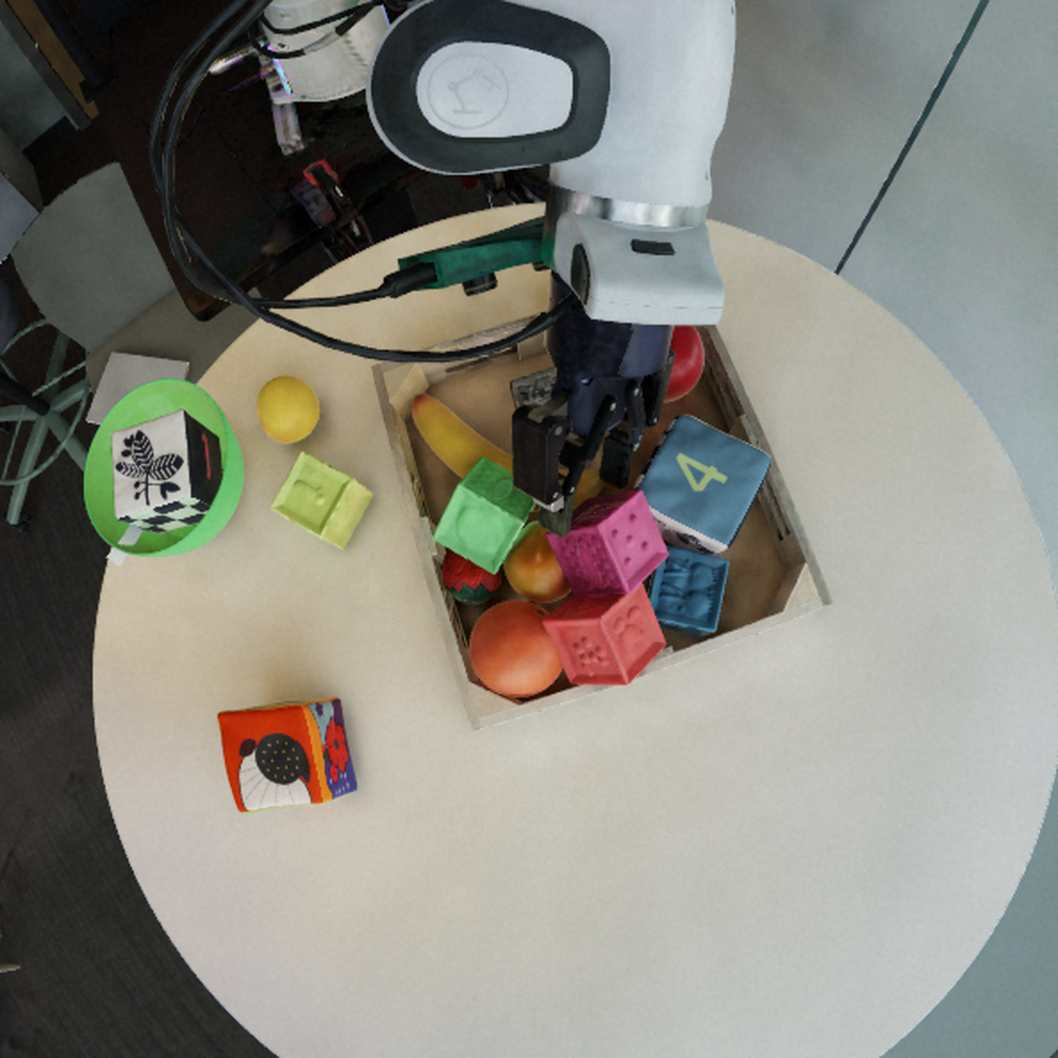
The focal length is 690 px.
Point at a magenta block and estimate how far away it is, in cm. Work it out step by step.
Pixel: (612, 553)
Edge pixels: (560, 566), (656, 525)
Size in pixels = √((656 − 560)² + (566 − 525)²) = 104 px
Real size ≈ 7.4 cm
Depth = focal length × real size / size in pixels = 690 × 7.4 / 104 = 49.1 cm
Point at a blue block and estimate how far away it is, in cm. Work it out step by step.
Pixel: (689, 461)
Edge pixels: (646, 462), (749, 513)
Size in pixels = √((749 − 646)² + (513 − 462)²) = 115 px
Real size ≈ 8.2 cm
Depth = focal length × real size / size in pixels = 690 × 8.2 / 115 = 49.2 cm
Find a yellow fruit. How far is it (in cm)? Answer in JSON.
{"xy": [291, 413], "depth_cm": 53.5}
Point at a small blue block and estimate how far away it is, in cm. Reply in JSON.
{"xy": [677, 578], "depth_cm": 49.2}
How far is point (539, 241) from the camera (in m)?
0.376
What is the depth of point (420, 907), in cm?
47.0
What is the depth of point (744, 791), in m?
0.501
